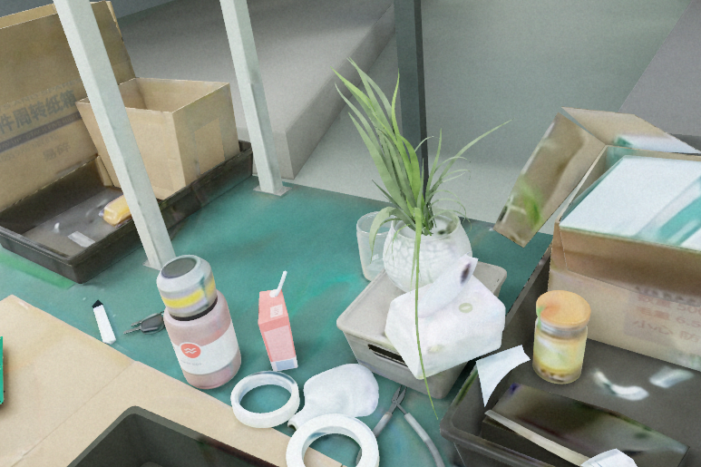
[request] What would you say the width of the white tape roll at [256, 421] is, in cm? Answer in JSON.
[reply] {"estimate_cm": 9.5}
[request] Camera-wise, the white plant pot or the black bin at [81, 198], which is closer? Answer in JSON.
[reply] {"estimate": "white plant pot"}
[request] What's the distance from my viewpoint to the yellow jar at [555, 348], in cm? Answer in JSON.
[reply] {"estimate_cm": 71.9}
